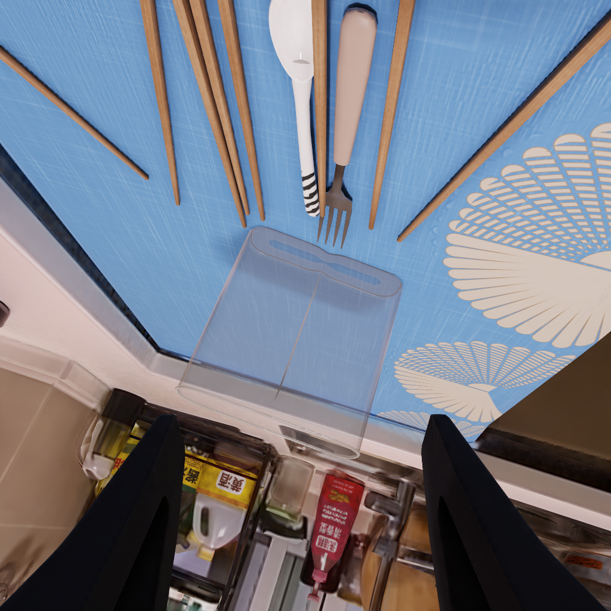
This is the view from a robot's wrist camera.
greater camera distance (the brown wooden chopstick near (398,46), the clear utensil holder near (316,392)):
the clear utensil holder
spatial distance pixel (151,53) to pixel (439,324):
32.6 cm
the fork near (351,68) camera depth:
24.7 cm
pixel (476,565) z distance from camera:
7.7 cm
depth to the red dish soap bottle near (334,506):
120.4 cm
pixel (133,234) depth (from camera):
51.7 cm
pixel (439,324) depth value:
47.6 cm
